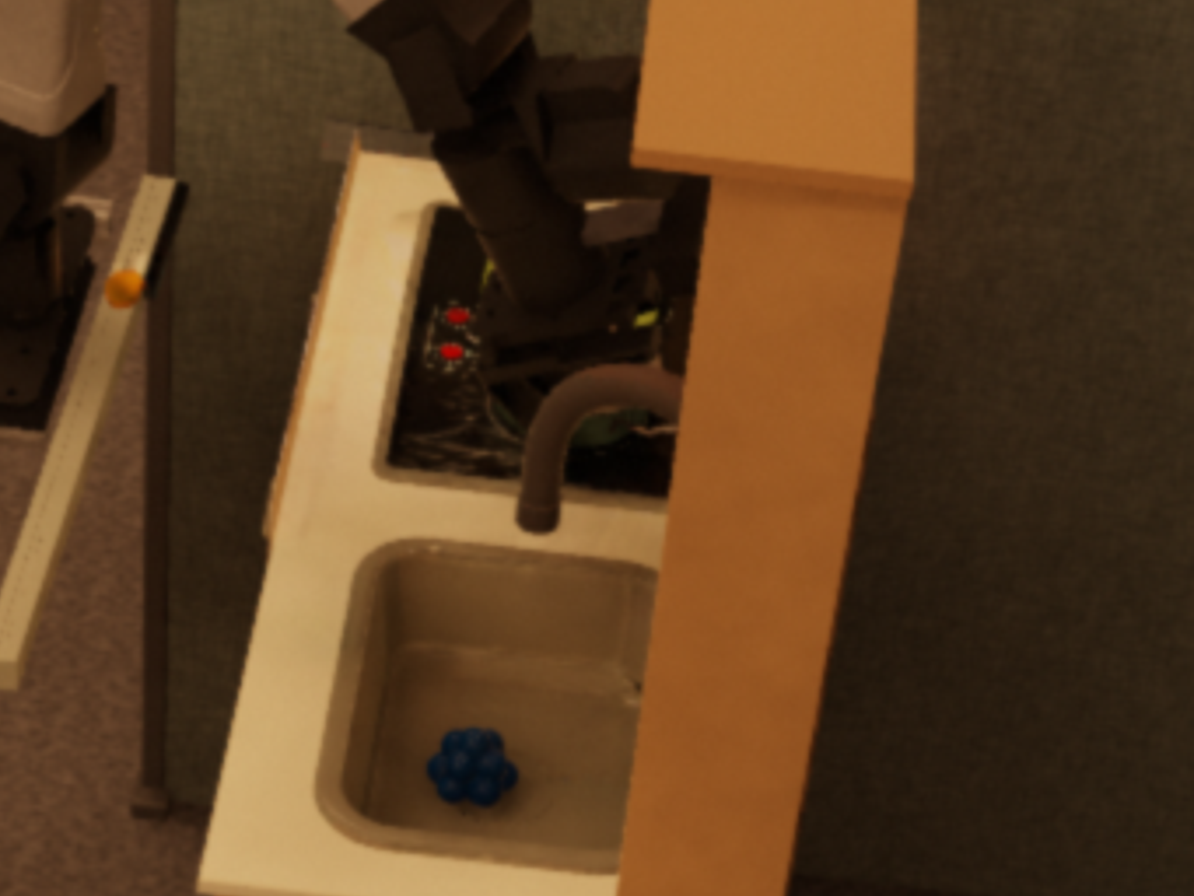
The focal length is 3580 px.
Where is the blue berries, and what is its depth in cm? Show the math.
Location: (470, 778)
Edge pixels: (428, 768), (518, 768)
Size in pixels = 518 - 428 = 90 px
Actual size ≈ 4.7 cm
Distance = focal length · actual size / size in pixels = 3580 · 4.7 / 90 = 187.0 cm
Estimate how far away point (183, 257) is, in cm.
236.5
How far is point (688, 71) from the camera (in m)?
1.477
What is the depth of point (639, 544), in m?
1.946
